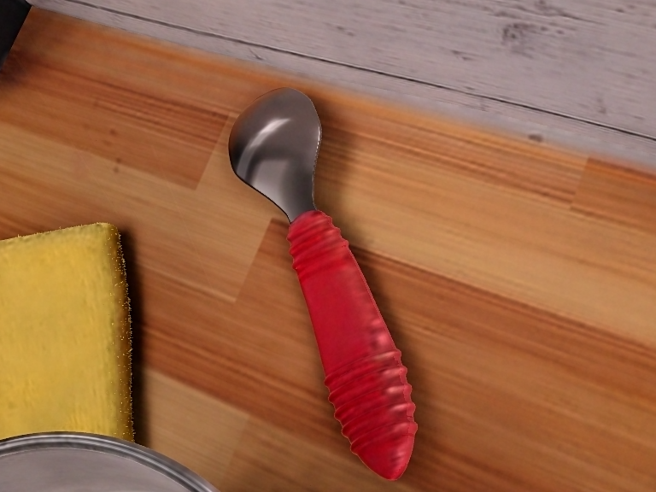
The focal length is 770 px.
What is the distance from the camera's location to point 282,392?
236mm

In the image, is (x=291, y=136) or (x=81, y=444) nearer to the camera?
(x=81, y=444)

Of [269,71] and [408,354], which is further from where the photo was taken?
[269,71]

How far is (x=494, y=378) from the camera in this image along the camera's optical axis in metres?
0.219

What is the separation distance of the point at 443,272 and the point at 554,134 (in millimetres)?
55

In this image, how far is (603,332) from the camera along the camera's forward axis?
0.702 ft

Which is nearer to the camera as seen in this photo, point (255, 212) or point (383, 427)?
point (383, 427)

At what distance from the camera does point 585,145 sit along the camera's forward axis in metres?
0.231

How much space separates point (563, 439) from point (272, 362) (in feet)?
0.290

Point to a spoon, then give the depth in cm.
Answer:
(344,338), 22.5 cm

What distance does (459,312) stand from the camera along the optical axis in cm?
22.7

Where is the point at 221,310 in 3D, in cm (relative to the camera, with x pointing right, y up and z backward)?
(-3.4, -2.1, -25.0)

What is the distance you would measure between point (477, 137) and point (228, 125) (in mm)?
87

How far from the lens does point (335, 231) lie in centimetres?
23.4

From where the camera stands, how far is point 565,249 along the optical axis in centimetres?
22.4

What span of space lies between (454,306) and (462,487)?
0.168ft

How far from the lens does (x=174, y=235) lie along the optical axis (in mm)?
263

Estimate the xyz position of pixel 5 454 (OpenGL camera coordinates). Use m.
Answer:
(-0.064, -0.042, -0.156)
